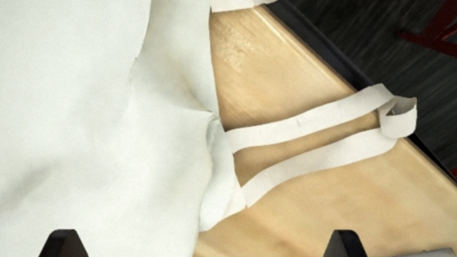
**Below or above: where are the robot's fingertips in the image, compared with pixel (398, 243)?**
The robot's fingertips appear above pixel (398, 243) in the image.

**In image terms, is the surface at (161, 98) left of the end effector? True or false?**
true

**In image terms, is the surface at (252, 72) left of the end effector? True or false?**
false

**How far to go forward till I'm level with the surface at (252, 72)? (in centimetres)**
Still 18.2 cm.

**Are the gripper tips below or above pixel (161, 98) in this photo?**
The gripper tips appear below pixel (161, 98) in the photo.

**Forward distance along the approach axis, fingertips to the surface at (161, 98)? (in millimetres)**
114 mm more.

